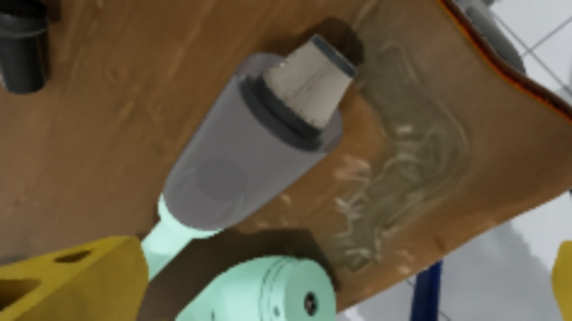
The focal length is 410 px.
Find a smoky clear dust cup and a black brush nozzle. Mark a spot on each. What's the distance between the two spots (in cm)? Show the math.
Smoky clear dust cup: pixel (195, 200), depth ≈ 27.7 cm
Black brush nozzle: pixel (20, 49), depth ≈ 34.1 cm
Gap across the image ≈ 20.2 cm
Depth gap = 34.1 - 27.7 = 6.4 cm
Straight-line distance = √(gap across the image² + depth gap²) = √(20.2² + 6.4²) = 21.2 cm
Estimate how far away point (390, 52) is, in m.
0.268
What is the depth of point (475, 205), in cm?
29.3
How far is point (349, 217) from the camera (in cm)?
33.6
